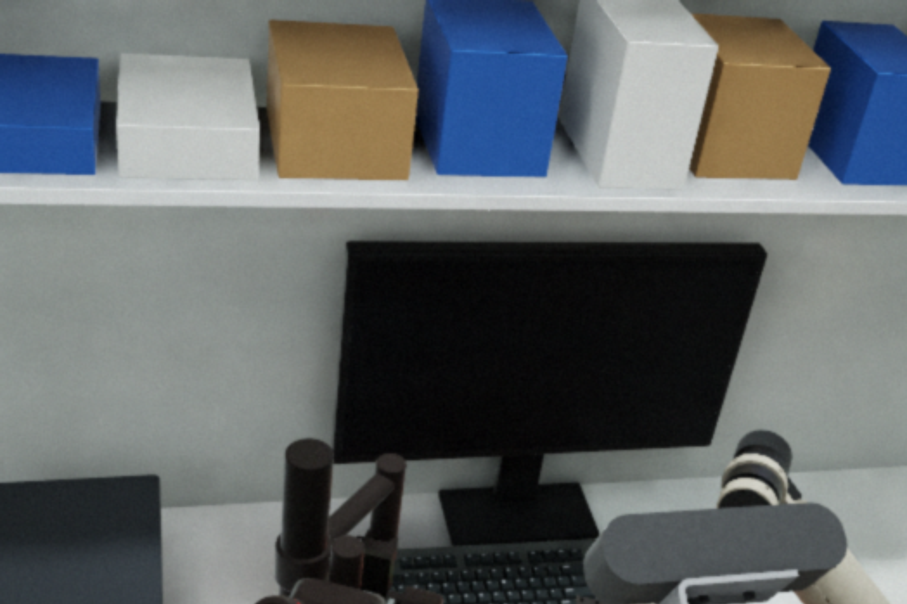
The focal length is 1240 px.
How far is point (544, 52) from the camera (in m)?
1.238
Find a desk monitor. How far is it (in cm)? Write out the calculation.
Pixel: (623, 352)
Endpoints: (334, 392), (725, 395)
Apparent size = sqrt((725 - 334)^2 + (395 - 392)^2) = 391 px
Real size ≈ 52.8 cm
Depth = focal length * real size / apparent size = 1240 * 52.8 / 391 = 167.4 cm
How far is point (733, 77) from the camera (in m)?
1.313
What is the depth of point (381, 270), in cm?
143.8
